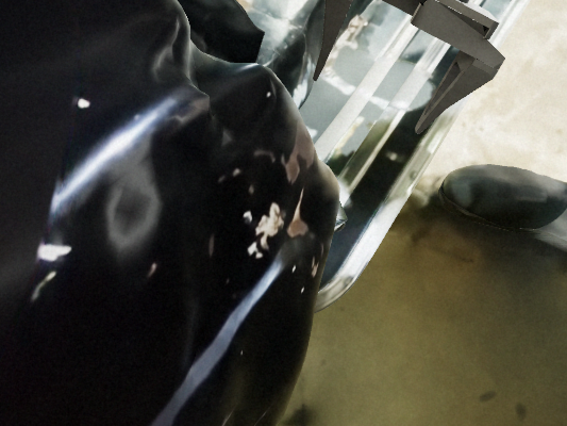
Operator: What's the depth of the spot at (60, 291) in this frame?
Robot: 21.5 cm
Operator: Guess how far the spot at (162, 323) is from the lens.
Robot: 24.3 cm
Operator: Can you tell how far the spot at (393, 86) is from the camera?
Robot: 65.2 cm
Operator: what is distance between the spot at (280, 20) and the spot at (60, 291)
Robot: 46.6 cm
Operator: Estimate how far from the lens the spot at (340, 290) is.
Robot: 53.7 cm
